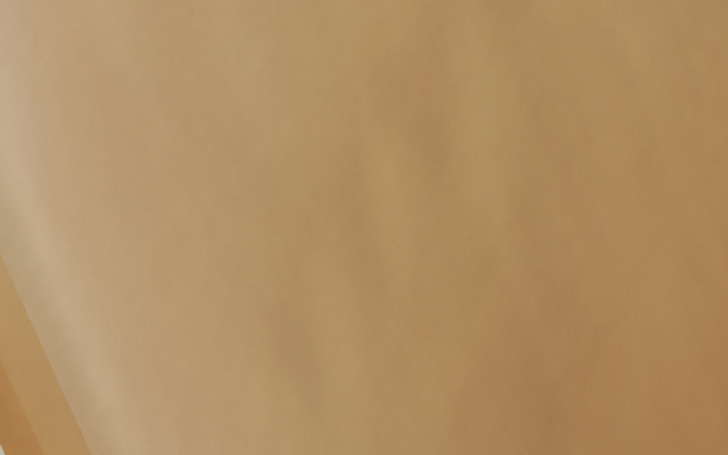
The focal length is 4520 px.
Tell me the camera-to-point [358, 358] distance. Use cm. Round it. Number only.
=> 106
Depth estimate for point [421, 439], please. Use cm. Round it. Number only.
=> 109
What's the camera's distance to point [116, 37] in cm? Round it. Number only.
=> 96
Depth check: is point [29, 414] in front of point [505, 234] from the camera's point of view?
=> yes
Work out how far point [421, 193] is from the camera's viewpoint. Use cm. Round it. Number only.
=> 109
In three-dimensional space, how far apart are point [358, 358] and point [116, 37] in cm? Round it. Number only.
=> 13
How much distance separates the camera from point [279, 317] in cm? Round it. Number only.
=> 102
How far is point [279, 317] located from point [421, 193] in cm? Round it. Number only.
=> 8
